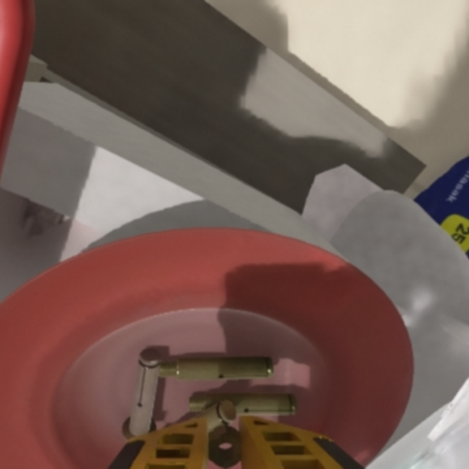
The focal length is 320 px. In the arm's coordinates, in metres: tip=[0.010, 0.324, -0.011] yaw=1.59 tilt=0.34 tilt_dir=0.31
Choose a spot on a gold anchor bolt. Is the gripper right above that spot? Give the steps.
Gold anchor bolt: at (240, 370)
Spot straight below the gripper: (210, 348)
Gap right in the image ≈ 0.014 m
Gap up in the image ≈ -0.006 m
Image right, in the arm's axes = (cos(yaw), sin(yaw)) = (cos(1.59), sin(1.59)) = (-0.019, 1.000)
Image up, in the arm's axes = (-sin(yaw), cos(yaw)) = (-1.000, -0.019)
Move = gap right · image right + gap up · image up = 0.014 · (-0.019, 1.000) + (-0.006) · (-1.000, -0.019) = (0.006, 0.014) m
Goal = tip + move = (0.010, 0.324) + (0.006, 0.014) = (0.016, 0.338) m
Distance to move = √(0.006² + 0.014²) = 0.015 m
Lined up (within 0.02 m)? 0.015 < 0.02, so yes
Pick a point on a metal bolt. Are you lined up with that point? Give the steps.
Metal bolt: at (143, 378)
Spot straight below the gripper: (210, 348)
Gap right in the image ≈ -0.035 m
Gap up in the image ≈ -0.005 m
Image right, in the arm's axes = (cos(yaw), sin(yaw)) = (cos(1.59), sin(1.59)) = (-0.019, 1.000)
Image up, in the arm's axes = (-sin(yaw), cos(yaw)) = (-1.000, -0.019)
Move = gap right · image right + gap up · image up = -0.035 · (-0.019, 1.000) + (-0.005) · (-1.000, -0.019) = (0.006, -0.035) m
Goal = tip + move = (0.010, 0.324) + (0.006, -0.035) = (0.016, 0.289) m
Distance to move = √(0.006² + (-0.035)²) = 0.036 m
Lined up (within 0.02 m)? 0.036 ≥ 0.02, so no
